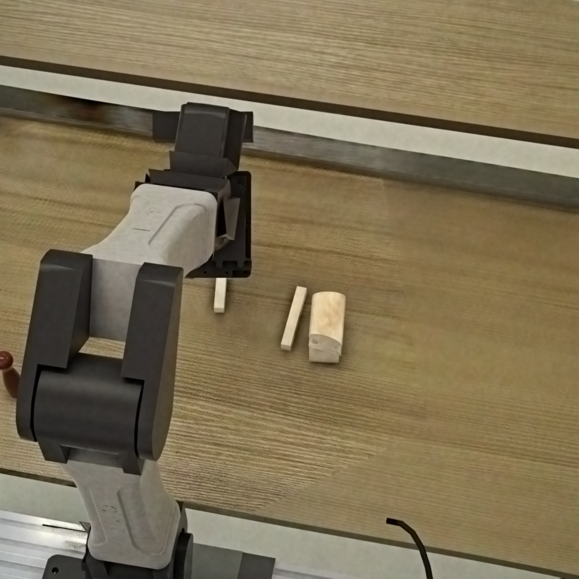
### In this picture, how far from the camera is point (386, 55)?
A: 5 feet
B: 2 feet
C: 3 feet
D: 1 foot
A

### In the actual world, the wooden round-topped block at (328, 326) is how far from point (307, 19)?
1 foot

### Is it the case that point (387, 464) lies farther from the camera than point (135, 305)?
A: No
B: Yes
B

